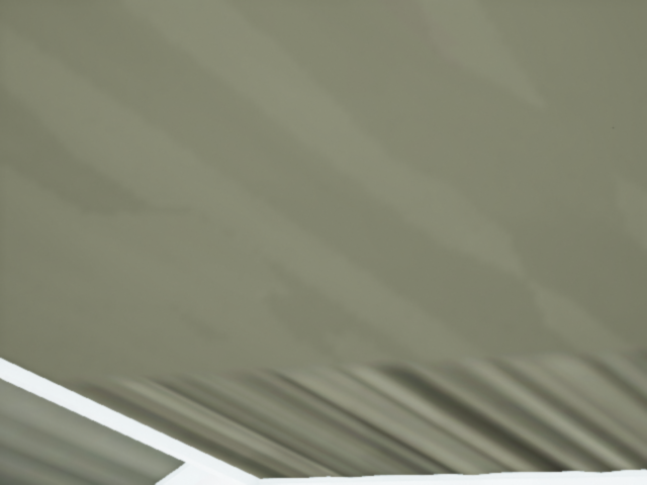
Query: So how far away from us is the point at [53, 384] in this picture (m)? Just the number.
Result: 1.409
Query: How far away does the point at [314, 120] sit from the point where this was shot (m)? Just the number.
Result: 0.933
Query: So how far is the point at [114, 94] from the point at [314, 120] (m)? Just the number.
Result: 0.082
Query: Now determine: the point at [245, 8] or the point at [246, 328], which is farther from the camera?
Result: point at [246, 328]
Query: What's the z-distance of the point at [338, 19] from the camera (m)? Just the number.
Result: 0.831
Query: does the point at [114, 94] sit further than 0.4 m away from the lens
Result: Yes.
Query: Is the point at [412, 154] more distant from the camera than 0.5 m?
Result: Yes.
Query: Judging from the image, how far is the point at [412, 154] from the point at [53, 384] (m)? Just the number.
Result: 0.508
